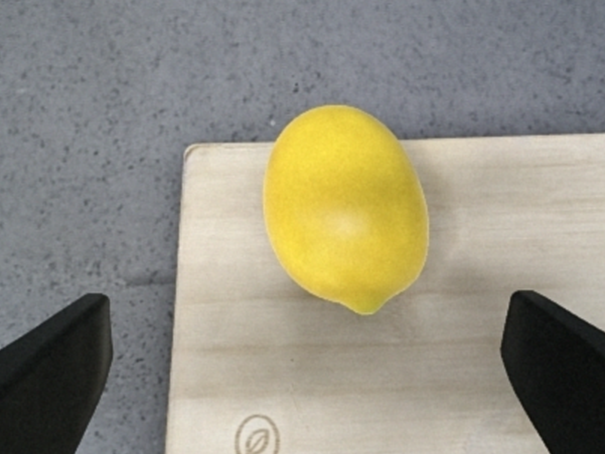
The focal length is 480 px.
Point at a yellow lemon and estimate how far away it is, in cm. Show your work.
Pixel: (330, 214)
Endpoints: (284, 130), (405, 288)
Apparent size = sqrt((405 - 284)**2 + (288 - 130)**2) = 199 px
Physical size ~ 7.5 cm
Depth = focal length * physical size / apparent size = 480 * 7.5 / 199 = 18.1 cm
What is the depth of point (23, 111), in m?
0.27
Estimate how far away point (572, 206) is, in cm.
22.7
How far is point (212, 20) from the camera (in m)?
0.29
